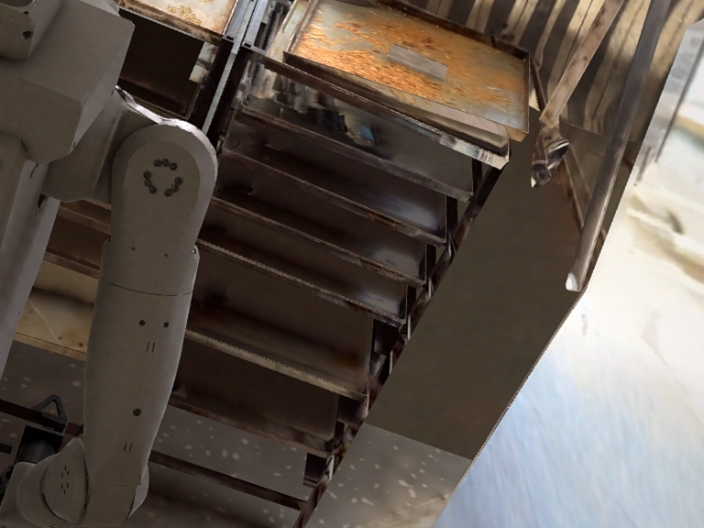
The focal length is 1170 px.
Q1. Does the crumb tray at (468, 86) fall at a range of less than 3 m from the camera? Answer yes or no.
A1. Yes.

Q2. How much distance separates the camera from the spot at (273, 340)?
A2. Depth: 2.45 m.

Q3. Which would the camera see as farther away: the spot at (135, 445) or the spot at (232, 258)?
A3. That's the spot at (232, 258).

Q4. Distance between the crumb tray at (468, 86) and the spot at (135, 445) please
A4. Best guess: 1.08 m.

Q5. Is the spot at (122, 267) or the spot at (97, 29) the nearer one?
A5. the spot at (97, 29)

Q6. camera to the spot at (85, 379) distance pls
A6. 1.43 m.

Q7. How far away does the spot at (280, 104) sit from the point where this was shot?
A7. 2.18 m, roughly.

